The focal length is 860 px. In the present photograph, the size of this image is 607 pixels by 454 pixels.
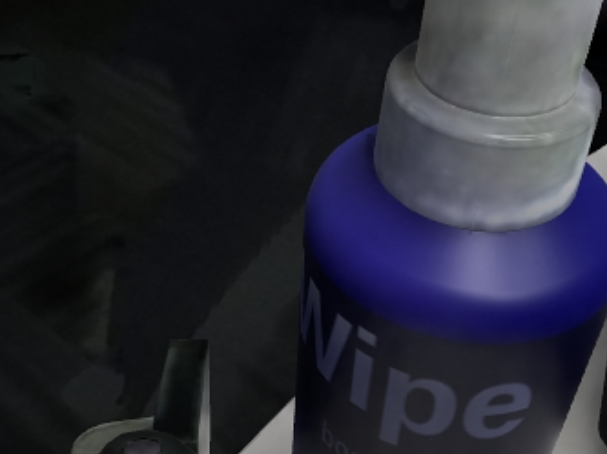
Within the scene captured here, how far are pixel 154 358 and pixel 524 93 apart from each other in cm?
114.6

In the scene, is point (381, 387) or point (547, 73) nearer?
point (547, 73)

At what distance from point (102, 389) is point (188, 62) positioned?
88.2 centimetres

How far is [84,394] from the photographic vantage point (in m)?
1.158

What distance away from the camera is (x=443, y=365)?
12.4cm

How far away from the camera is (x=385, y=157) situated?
0.125 m

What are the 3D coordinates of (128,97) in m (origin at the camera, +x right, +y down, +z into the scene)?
(-0.353, -0.261, 1.724)

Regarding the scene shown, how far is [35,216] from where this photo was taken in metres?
1.436

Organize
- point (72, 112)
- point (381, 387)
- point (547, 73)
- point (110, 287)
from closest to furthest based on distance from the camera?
point (547, 73) → point (381, 387) → point (110, 287) → point (72, 112)

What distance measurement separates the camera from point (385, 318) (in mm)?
123

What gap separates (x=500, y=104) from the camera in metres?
0.112

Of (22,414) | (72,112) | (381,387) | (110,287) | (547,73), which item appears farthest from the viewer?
(72,112)

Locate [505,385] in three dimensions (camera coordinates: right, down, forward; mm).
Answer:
(30, 23, 127)

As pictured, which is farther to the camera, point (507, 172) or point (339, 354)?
point (339, 354)

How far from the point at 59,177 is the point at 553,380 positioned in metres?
1.470

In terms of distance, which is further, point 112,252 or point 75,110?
point 75,110

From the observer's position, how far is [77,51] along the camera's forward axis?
1.854 m

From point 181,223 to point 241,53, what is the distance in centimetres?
57.6

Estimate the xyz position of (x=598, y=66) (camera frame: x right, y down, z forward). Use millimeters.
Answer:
(633, -344, 1886)

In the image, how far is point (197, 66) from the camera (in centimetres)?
182.6

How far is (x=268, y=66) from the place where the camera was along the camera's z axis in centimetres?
183.6

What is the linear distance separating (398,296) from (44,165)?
1508mm

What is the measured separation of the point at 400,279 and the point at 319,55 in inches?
70.82
